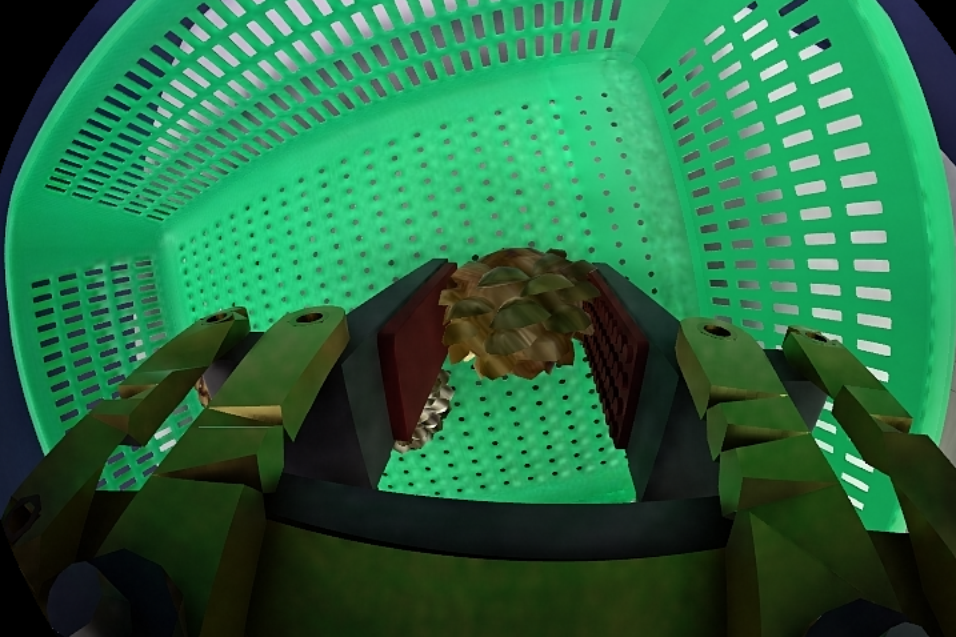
| end effector approach offset of the green plastic basket at pixel <682, 0> | 0.8in. |
| sideways and up-down fingertip shift to the green plastic basket at pixel <682, 0> | 2.3in to the right, then 4.4in up. |
